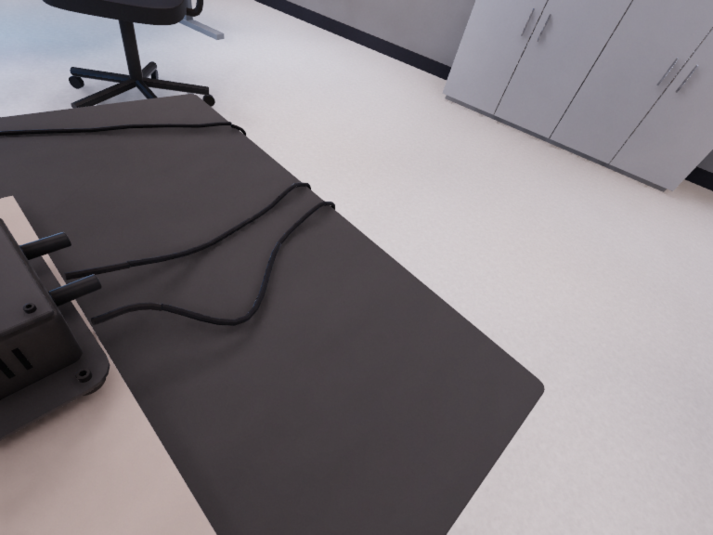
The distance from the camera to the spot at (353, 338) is 28.4 centimetres.
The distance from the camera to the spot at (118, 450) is 19.4 centimetres.
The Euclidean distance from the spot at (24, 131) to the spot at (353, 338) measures 37.8 centimetres.
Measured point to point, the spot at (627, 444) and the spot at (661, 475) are 10.0 centimetres apart.
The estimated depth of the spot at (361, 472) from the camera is 22.1 centimetres.
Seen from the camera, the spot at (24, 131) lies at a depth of 36.7 centimetres.
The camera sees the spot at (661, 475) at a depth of 104.6 centimetres.
